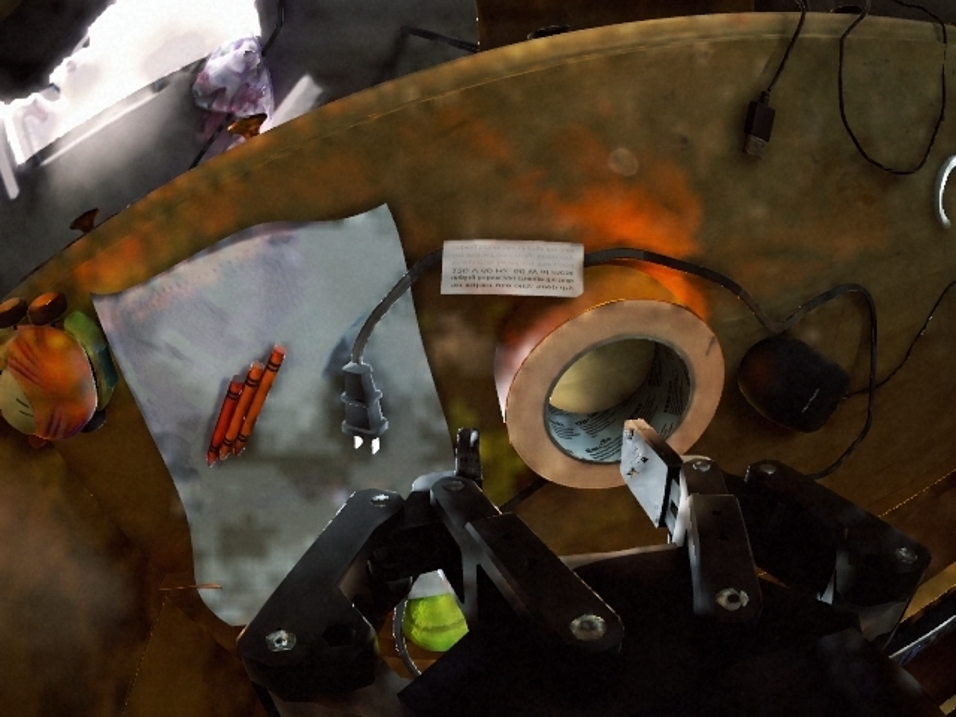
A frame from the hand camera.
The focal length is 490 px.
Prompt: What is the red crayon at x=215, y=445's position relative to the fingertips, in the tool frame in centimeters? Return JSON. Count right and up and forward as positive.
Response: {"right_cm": -19.0, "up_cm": -5.5, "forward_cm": 11.5}

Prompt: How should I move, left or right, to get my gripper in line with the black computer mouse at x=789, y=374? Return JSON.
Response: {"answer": "right"}

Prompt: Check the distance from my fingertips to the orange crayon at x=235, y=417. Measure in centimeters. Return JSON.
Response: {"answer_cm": 20.5}

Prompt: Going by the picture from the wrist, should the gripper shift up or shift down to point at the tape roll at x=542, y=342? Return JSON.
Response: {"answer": "up"}

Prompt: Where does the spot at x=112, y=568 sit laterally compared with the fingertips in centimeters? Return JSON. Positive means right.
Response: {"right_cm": -34.0}

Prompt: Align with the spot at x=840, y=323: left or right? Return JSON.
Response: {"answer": "right"}

